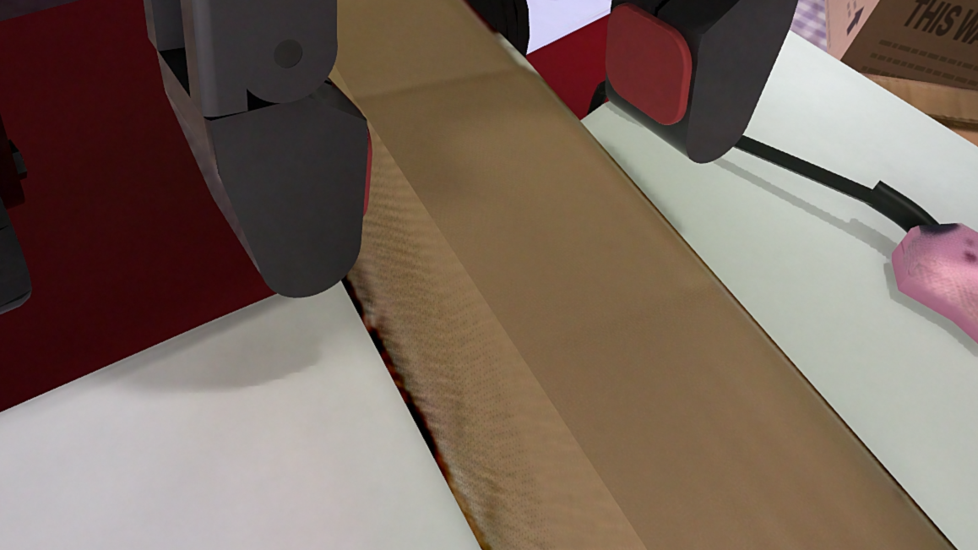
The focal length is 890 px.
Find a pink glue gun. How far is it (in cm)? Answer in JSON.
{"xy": [950, 253], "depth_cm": 27.3}
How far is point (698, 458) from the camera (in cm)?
17.8
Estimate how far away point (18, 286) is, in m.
0.42
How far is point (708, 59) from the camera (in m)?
0.24
